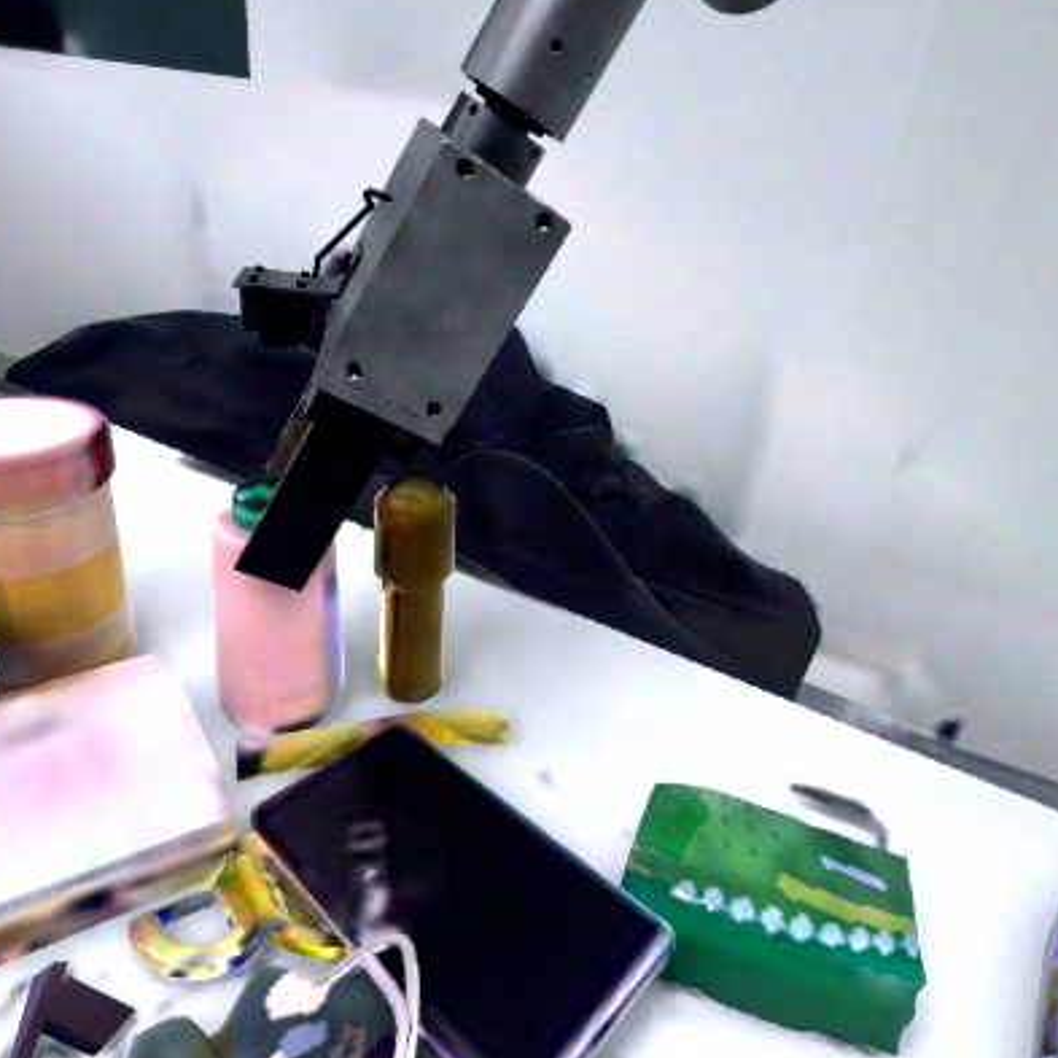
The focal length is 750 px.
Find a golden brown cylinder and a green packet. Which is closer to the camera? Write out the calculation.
Golden brown cylinder: pixel (413, 636), depth: about 35.5 cm
Green packet: pixel (755, 905), depth: about 26.8 cm
Comparison: 26.8 < 35.5
Closer: green packet
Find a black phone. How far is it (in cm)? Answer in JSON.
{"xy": [510, 989], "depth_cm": 23.6}
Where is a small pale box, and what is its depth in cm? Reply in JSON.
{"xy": [44, 787], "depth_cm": 26.8}
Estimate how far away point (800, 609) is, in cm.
138.0
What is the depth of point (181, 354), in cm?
127.5
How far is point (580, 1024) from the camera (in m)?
0.229
